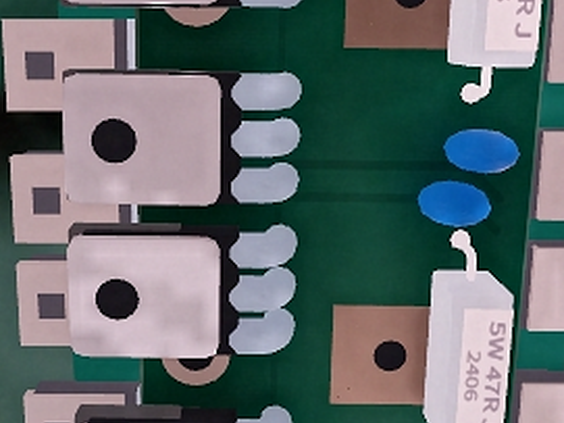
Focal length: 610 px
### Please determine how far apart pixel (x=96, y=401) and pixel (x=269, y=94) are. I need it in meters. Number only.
0.070

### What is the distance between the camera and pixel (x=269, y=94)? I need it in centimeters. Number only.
6.5

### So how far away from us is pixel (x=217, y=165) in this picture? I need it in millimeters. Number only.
67

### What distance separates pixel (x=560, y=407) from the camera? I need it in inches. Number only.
4.5

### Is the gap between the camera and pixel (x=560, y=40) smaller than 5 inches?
Yes

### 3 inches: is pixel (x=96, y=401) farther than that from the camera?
Yes

